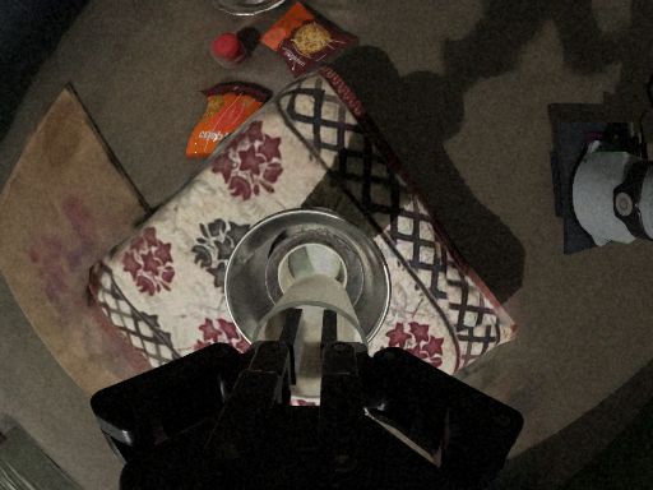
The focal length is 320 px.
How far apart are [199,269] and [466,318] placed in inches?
14.74

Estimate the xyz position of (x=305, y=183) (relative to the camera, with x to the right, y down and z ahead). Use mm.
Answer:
(-25, -75, 375)

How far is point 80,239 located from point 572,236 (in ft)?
3.167

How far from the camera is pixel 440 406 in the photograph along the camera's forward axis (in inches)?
3.27

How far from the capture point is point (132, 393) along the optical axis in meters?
0.077

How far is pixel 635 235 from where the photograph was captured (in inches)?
12.00

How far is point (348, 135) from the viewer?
1.193 ft

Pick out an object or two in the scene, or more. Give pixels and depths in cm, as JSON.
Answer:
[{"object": "snack packet", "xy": [293, 36], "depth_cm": 43.8}]

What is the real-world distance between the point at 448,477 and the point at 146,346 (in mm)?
499

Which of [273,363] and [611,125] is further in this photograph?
[611,125]

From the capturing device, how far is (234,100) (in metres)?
0.464

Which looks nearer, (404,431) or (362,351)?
(404,431)

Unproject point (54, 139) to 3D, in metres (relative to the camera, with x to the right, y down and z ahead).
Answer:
(-0.611, -0.236, 0.495)

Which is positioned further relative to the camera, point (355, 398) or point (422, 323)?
point (422, 323)

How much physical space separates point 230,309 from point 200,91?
16.75 inches

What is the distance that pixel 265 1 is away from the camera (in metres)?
0.453

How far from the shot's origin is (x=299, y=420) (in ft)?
0.255

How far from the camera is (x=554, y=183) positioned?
0.508m
